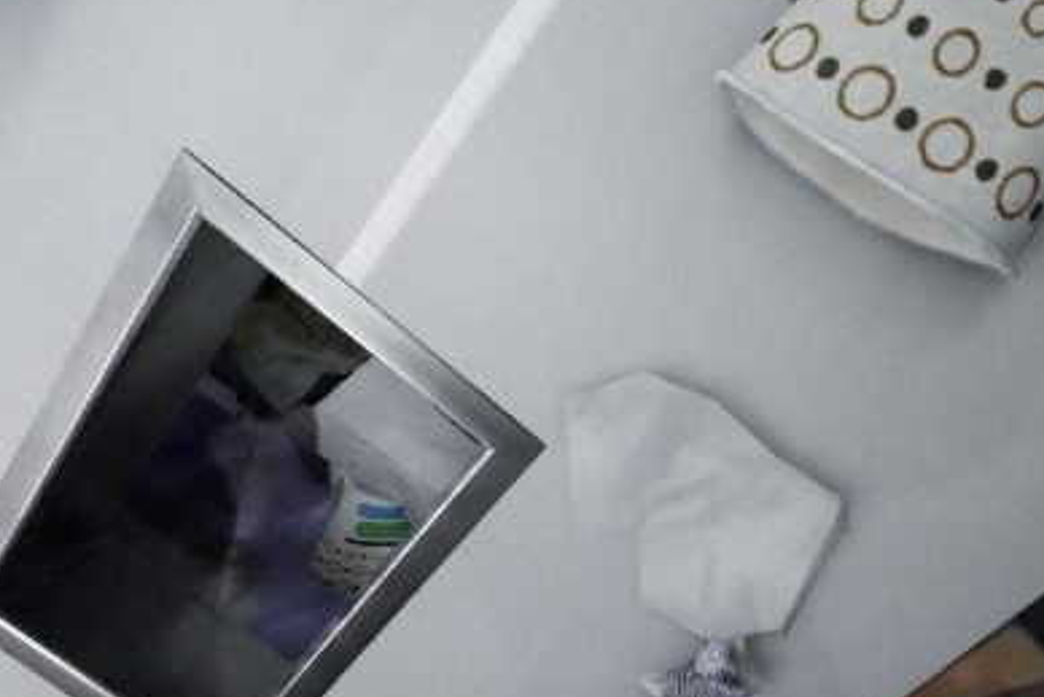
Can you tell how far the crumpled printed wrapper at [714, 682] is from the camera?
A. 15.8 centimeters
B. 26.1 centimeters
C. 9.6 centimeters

B.

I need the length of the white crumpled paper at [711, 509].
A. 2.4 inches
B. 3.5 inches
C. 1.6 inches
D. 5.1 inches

D.

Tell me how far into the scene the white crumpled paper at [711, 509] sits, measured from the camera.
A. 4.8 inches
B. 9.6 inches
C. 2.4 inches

B.

